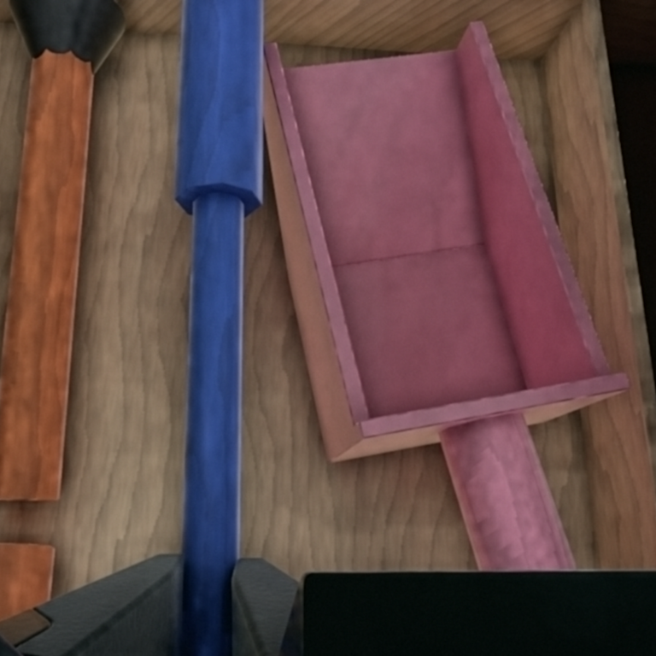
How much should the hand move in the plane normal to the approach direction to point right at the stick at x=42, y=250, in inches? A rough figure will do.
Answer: 1 to the left, then 2 up
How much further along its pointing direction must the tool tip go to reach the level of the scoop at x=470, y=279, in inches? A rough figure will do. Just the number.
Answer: 2
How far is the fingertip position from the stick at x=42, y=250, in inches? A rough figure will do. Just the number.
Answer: 3
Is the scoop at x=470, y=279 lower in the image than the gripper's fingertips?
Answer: no
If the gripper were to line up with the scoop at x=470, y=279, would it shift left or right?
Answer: right
